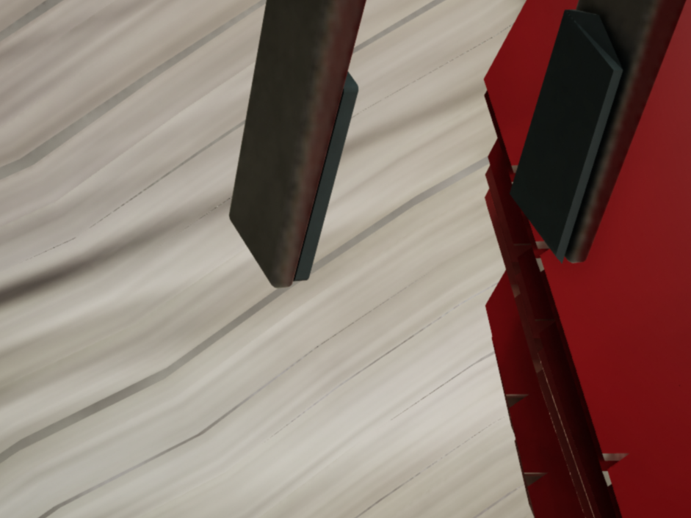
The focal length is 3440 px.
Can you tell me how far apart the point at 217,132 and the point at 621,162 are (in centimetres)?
87.2

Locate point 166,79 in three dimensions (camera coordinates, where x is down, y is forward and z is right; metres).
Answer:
(-0.076, 1.451, -0.076)

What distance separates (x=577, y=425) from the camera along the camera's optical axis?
673 mm

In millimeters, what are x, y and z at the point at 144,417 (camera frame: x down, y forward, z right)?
(73, 1586, -93)

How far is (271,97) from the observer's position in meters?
0.61

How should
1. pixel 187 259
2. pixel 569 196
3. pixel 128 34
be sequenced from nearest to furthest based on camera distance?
pixel 569 196
pixel 128 34
pixel 187 259

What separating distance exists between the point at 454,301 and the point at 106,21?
0.31 meters

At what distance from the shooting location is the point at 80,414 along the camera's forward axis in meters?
1.57

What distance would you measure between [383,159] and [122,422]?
0.557 ft

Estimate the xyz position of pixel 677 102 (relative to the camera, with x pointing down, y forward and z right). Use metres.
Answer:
(-0.032, 0.699, 0.068)

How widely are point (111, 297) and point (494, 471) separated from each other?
303 mm

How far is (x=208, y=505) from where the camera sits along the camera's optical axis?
5.391 ft

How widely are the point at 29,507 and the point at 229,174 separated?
0.644 ft

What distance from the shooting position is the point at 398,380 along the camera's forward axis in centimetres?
166.8

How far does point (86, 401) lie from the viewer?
1.57m

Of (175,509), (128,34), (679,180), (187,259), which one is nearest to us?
(679,180)

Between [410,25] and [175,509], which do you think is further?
[175,509]

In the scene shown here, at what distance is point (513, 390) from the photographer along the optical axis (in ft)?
2.41

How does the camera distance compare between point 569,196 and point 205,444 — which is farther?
point 205,444

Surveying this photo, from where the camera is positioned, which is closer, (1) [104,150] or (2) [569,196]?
(2) [569,196]

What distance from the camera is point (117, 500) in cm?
161.5

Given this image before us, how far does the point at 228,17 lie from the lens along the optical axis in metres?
1.46

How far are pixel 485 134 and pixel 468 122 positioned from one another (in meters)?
0.01
